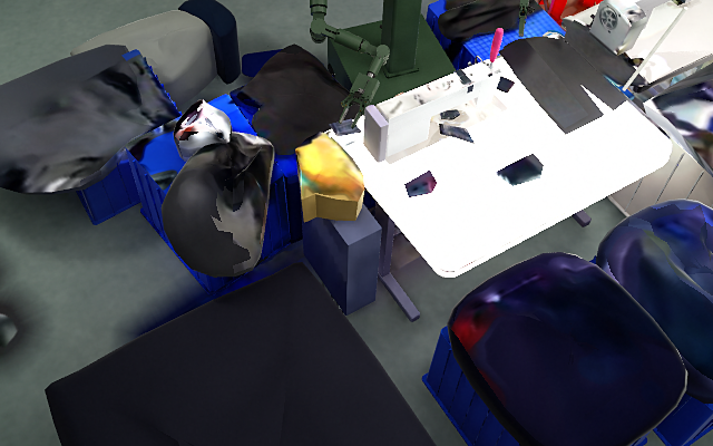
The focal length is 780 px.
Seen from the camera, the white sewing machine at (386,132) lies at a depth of 299 cm.
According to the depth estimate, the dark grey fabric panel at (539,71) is 344 cm from the camera.
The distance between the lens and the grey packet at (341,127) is 323 cm.
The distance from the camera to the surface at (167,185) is 330 cm.
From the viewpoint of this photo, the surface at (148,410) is 272 cm away.
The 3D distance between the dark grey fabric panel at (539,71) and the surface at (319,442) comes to 187 cm.
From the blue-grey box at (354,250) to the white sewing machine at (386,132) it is 49 cm.
